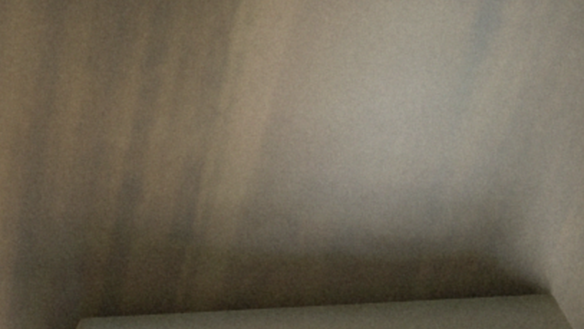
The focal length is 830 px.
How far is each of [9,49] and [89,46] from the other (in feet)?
0.056

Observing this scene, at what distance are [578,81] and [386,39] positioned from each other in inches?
1.60

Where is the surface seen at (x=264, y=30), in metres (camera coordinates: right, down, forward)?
(-0.006, -0.027, 0.171)

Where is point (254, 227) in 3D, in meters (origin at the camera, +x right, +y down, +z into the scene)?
(-0.008, 0.014, 0.186)

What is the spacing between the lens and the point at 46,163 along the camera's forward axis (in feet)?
0.591

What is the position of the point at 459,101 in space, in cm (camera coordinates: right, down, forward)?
(3.5, -1.3, 17.7)

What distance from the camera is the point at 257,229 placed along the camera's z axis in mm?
186

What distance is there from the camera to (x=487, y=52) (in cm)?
17.3

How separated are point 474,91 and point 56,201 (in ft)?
0.308

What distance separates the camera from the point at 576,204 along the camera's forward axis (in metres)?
0.185

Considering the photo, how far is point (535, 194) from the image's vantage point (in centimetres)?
18.4

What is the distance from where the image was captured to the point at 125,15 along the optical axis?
16.9 cm

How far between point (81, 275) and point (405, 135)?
8.0 cm

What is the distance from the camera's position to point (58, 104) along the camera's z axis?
0.575 feet

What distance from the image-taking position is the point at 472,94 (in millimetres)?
176

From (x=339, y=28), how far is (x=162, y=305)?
0.249ft

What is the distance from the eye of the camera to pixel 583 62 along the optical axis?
0.174 metres

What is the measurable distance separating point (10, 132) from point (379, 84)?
8.0cm

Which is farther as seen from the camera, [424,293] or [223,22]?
[424,293]
